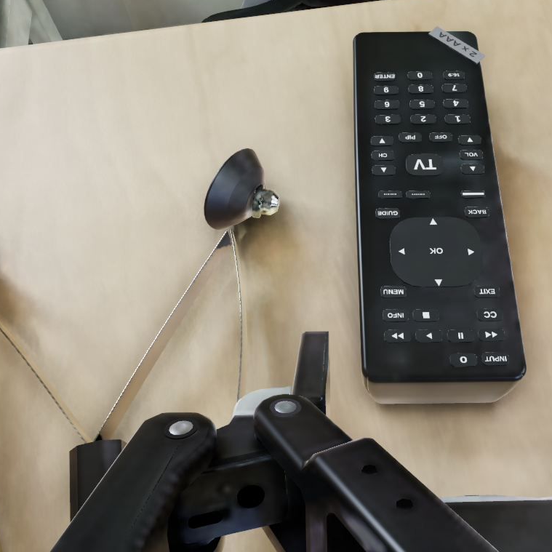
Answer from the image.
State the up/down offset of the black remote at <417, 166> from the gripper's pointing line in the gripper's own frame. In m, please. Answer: 0.038 metres up
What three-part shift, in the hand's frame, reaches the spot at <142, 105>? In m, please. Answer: 0.121 metres to the left, 0.057 metres up, 0.147 metres forward
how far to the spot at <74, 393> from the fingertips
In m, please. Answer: 0.144 metres
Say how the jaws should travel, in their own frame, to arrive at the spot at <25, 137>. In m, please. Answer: 0.171 metres to the left, 0.044 metres up, 0.134 metres forward
